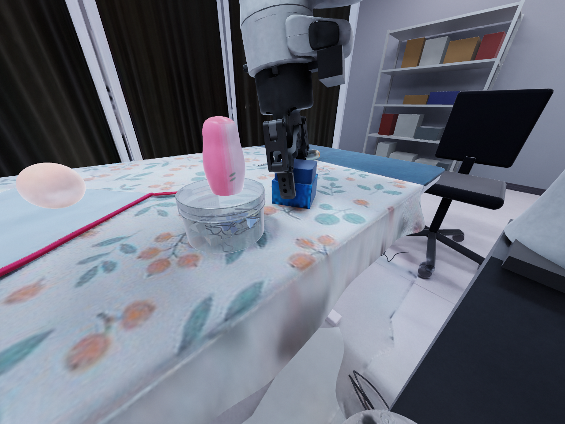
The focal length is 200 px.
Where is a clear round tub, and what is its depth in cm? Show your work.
Position in the image: (231, 238)
Edge pixels: (187, 237), (263, 228)
Size in pixels = √((263 − 187)² + (237 − 228)²) = 77 px
Real size ≈ 8.2 cm
Distance = focal length × real size ÷ size in pixels = 200 × 8.2 ÷ 77 = 21.3 cm
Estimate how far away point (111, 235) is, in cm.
23.5
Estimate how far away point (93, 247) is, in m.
0.21
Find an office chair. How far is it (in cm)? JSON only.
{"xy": [484, 140], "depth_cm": 130.3}
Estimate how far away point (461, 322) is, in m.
0.26
